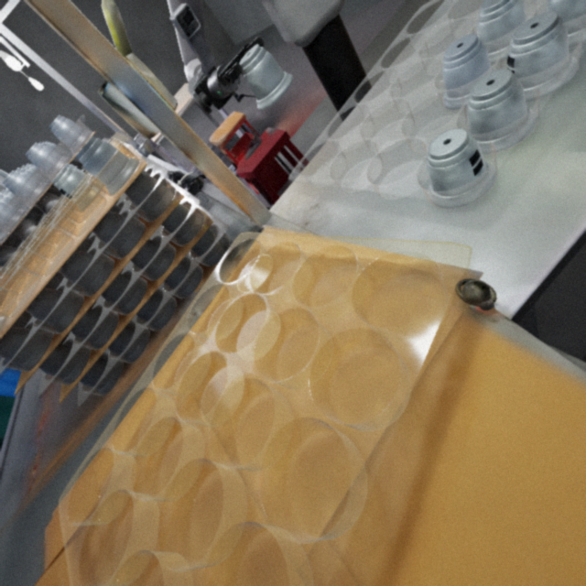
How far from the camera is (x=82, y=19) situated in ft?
1.37

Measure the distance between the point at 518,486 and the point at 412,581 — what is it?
4.56 inches

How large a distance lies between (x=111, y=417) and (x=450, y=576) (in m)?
0.69

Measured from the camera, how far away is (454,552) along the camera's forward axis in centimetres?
24.1

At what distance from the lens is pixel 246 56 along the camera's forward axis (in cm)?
57.2

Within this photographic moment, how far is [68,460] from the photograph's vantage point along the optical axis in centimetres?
69.7

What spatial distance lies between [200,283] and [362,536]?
0.60 m

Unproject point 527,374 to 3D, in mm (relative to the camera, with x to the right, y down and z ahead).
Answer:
(210, 73, 270)

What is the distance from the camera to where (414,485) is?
0.28m

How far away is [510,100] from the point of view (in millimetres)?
406

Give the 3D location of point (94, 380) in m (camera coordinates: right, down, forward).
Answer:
(-0.476, 0.210, 0.726)

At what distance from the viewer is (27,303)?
58.5cm

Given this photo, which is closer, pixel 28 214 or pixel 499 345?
pixel 499 345

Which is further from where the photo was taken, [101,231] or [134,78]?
[101,231]

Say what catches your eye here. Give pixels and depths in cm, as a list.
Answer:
- clear tray (240, 472): 32.3 cm
- grey upright post (164, 118): 51.4 cm
- grey housing (65, 124): 88.4 cm
- stool (227, 133): 206.4 cm

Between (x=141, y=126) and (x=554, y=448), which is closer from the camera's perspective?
(x=554, y=448)

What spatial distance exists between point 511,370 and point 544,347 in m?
0.03

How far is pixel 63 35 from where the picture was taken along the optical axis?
417 mm
